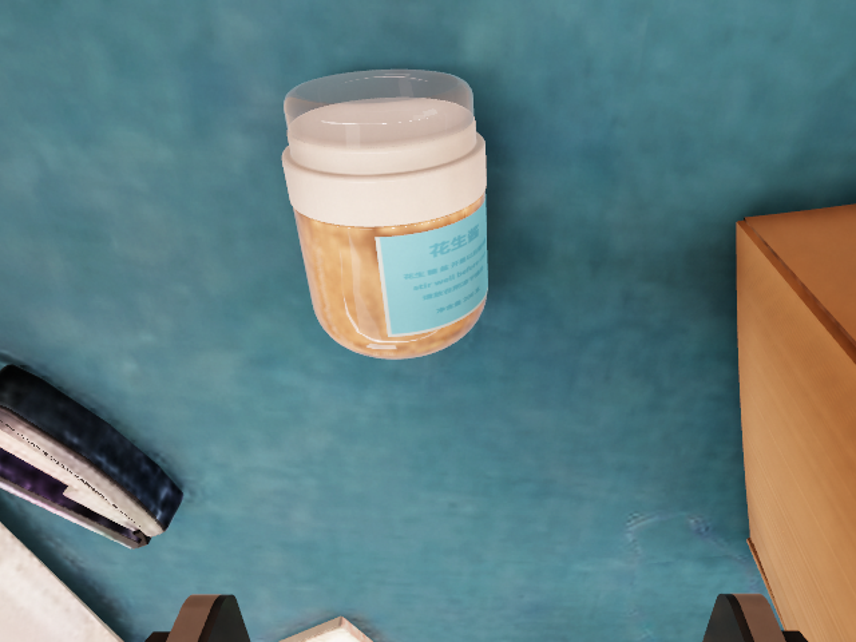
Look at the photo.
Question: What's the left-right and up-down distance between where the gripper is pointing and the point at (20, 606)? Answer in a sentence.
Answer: The in-plane displacement between the gripper axis and the point at (20, 606) amounts to 27.4 centimeters left and 23.3 centimeters down.

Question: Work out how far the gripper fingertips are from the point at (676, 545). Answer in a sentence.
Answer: The separation between the fingertips and the point at (676, 545) measures 31.8 centimeters.

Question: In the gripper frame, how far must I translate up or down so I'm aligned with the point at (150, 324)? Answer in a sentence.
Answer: The gripper's vertical error to the point at (150, 324), expressed in its own frame, is 5.6 centimeters down.

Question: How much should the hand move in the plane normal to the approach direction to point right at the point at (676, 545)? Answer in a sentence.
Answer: The in-plane displacement from the gripper axis to the point at (676, 545) amounts to 12.5 centimeters right and 22.4 centimeters down.

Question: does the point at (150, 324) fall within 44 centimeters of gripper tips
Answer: yes

